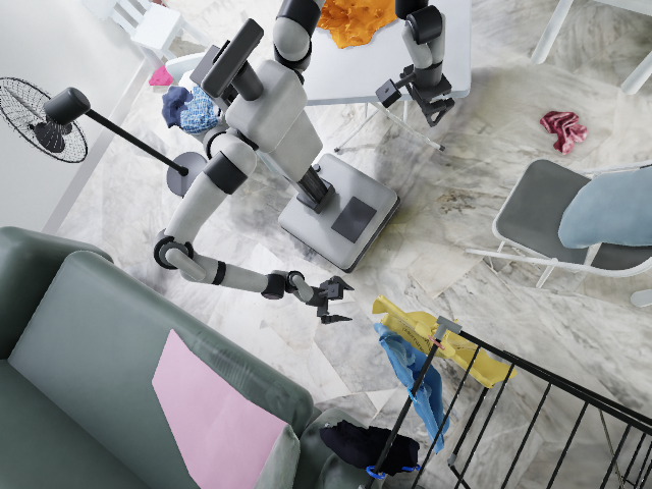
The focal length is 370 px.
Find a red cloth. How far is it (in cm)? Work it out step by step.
Location: (558, 125)
Edges: (550, 111), (573, 142)
Span in the image = √((573 - 550)² + (142 - 111)²) = 39 px
True span ≈ 20.1 cm
Depth = focal length · true span / span in the image = 370 · 20.1 / 39 = 190.7 cm
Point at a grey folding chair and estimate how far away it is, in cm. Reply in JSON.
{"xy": [528, 211], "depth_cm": 143.3}
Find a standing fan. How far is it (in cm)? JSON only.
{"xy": [56, 106], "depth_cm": 152.8}
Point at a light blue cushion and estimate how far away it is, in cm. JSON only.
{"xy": [603, 207], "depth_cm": 119.2}
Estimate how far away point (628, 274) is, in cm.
107.1
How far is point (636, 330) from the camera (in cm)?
162.9
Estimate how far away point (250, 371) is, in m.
1.563
